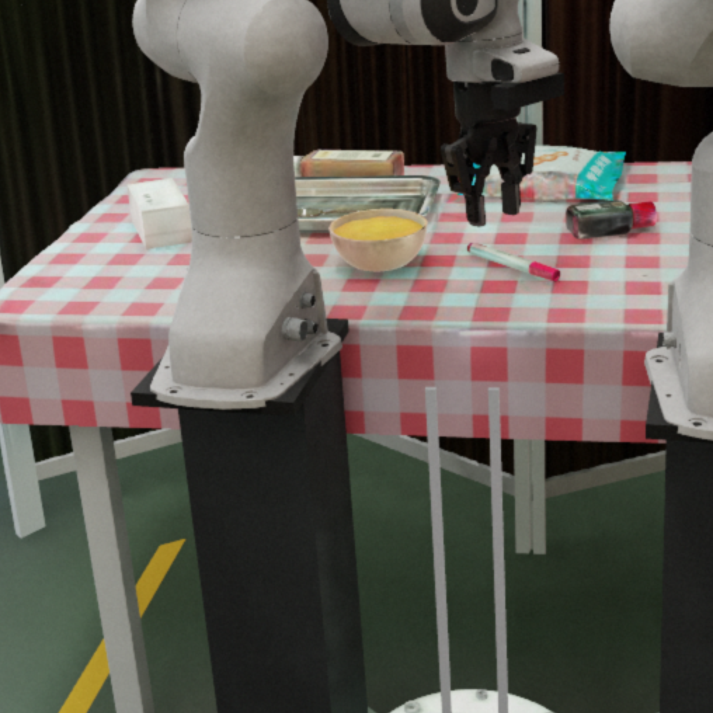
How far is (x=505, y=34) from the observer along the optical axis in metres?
1.49

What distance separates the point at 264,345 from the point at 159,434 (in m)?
1.30

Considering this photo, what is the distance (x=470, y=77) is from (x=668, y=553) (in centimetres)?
55.9

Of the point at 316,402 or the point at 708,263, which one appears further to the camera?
the point at 316,402

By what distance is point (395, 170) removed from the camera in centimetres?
192.6

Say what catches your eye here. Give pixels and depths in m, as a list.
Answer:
- bowl (382, 250): 1.597 m
- white box (150, 201): 1.779 m
- black bottle (609, 225): 1.682 m

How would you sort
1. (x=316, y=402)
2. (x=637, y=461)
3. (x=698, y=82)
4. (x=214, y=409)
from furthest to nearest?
1. (x=637, y=461)
2. (x=316, y=402)
3. (x=214, y=409)
4. (x=698, y=82)

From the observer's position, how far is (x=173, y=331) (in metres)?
1.34

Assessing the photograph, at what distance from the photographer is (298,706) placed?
155.9 cm

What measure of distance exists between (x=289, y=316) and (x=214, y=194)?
0.14 meters

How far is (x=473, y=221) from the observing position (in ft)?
5.19

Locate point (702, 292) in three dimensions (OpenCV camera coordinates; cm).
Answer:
(31.5, -5.8, 124.3)

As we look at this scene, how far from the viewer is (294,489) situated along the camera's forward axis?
1.43m

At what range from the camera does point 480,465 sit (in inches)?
93.91

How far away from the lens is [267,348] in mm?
1327

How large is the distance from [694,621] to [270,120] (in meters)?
0.65

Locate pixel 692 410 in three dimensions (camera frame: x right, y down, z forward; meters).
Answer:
(0.300, 0.048, 1.221)

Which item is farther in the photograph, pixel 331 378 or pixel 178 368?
pixel 331 378
